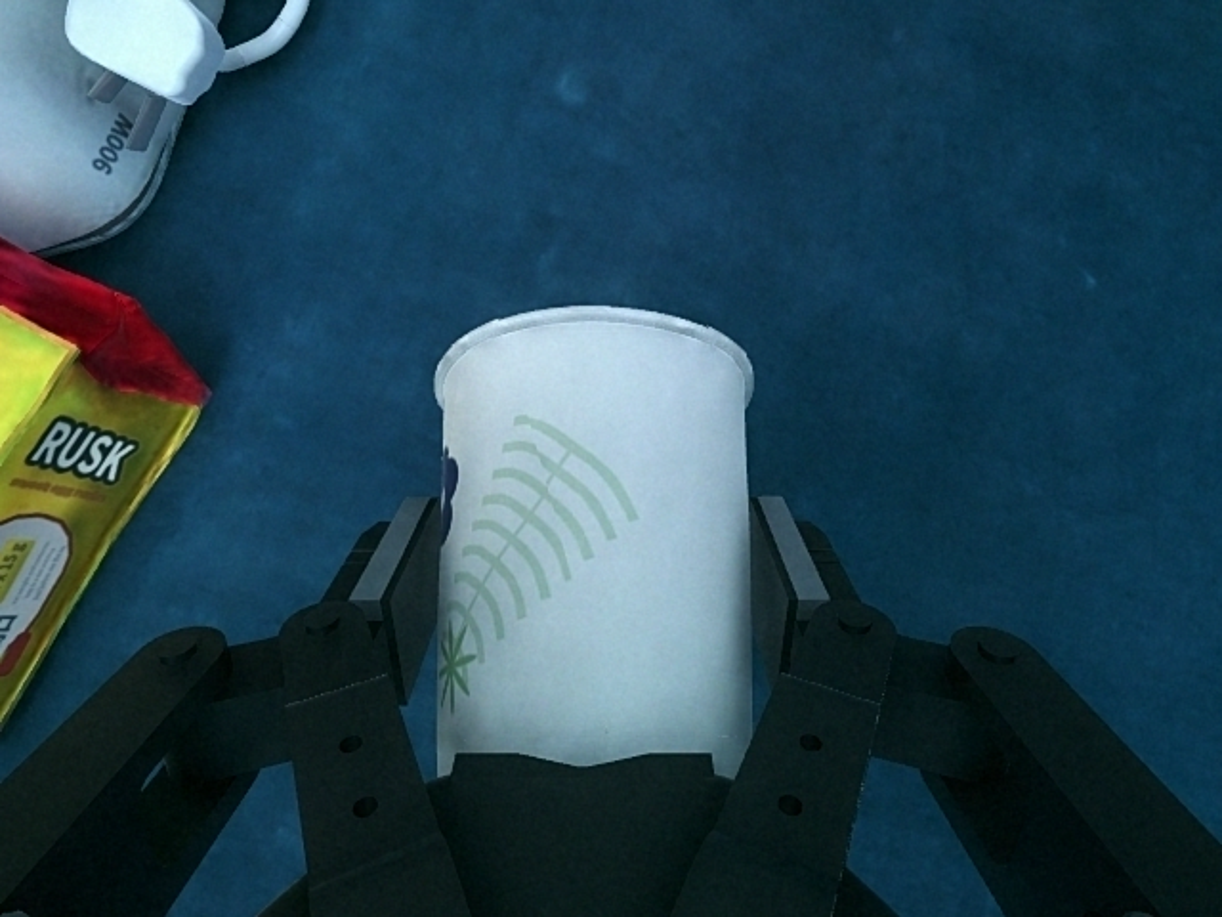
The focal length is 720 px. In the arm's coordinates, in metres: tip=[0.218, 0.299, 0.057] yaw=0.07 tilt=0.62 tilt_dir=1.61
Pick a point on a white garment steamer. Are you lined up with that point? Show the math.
White garment steamer: pixel (184, 39)
Where the gripper would land if lowered straight down: (595, 545)
Offset right in the image ≈ -0.114 m
Offset up in the image ≈ 0.140 m
Image right, in the arm's axes = (cos(yaw), sin(yaw)) = (cos(0.07), sin(0.07)) = (0.998, 0.070)
Image up, in the arm's axes = (-sin(yaw), cos(yaw)) = (-0.070, 0.998)
Move = offset right × image right + offset up × image up = -0.114 × (0.998, 0.070) + 0.140 × (-0.070, 0.998) = (-0.124, 0.132) m
Goal = tip + move = (0.218, 0.299) + (-0.124, 0.132) = (0.094, 0.431) m
Distance to move = √((-0.124)² + 0.132²) = 0.181 m
Lined up (within 0.02 m)? 0.181 ≥ 0.02, so no
